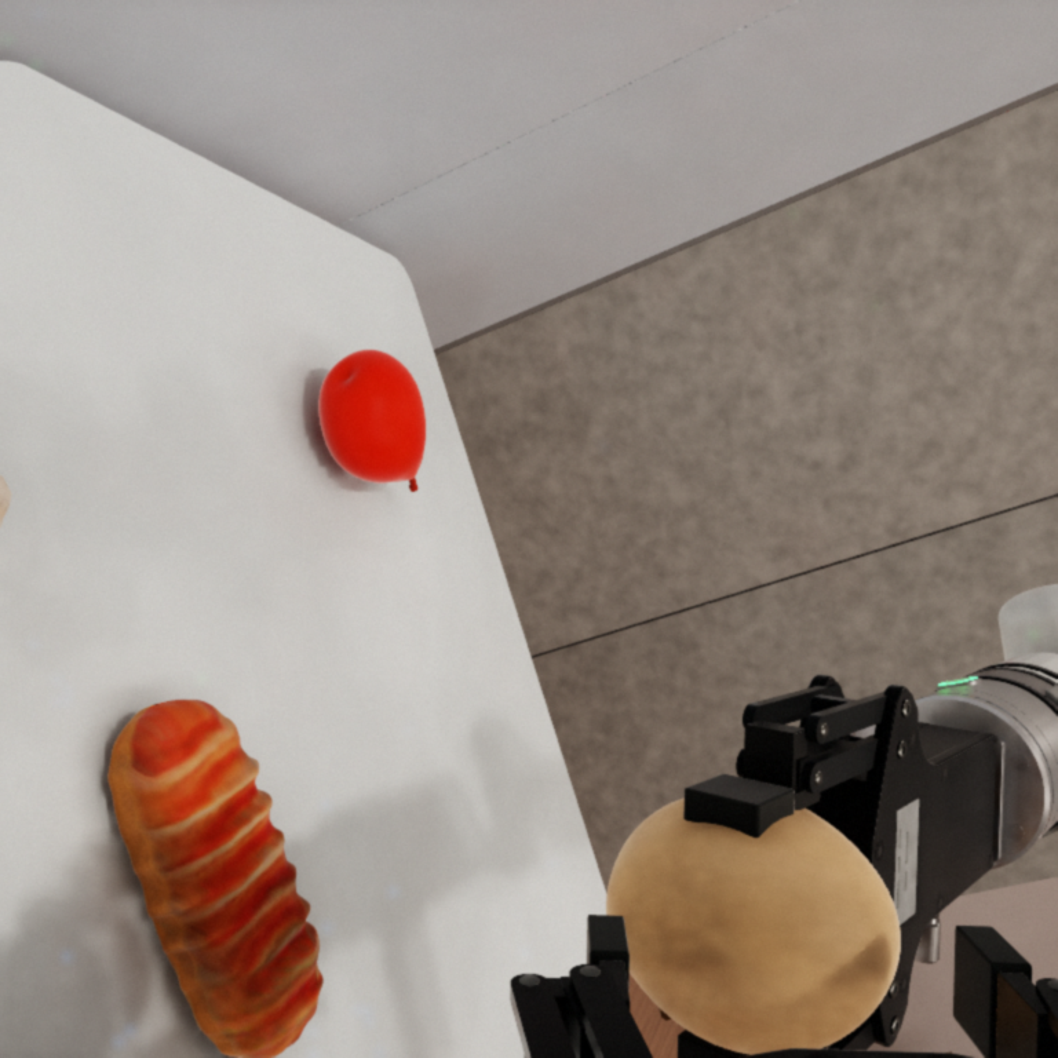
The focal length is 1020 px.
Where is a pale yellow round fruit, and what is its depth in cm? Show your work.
Location: (785, 934)
Edges: (741, 1052), (761, 834)
Size in the image = sqrt((761 - 741)^2 + (1052 - 834)^2) = 219 px
Real size ≈ 4.1 cm
Distance from the camera = focal length * real size / size in the image = 1020 * 4.1 / 219 = 19.1 cm
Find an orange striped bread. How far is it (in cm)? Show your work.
Location: (157, 776)
Edges: (156, 704), (280, 1053)
Size in the image = sqrt((280 - 156)^2 + (1053 - 704)^2) = 370 px
Real size ≈ 14.5 cm
Distance from the camera = focal length * real size / size in the image = 1020 * 14.5 / 370 = 40.0 cm
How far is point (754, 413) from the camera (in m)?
1.10
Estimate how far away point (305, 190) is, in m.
0.74
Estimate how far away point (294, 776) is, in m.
0.51
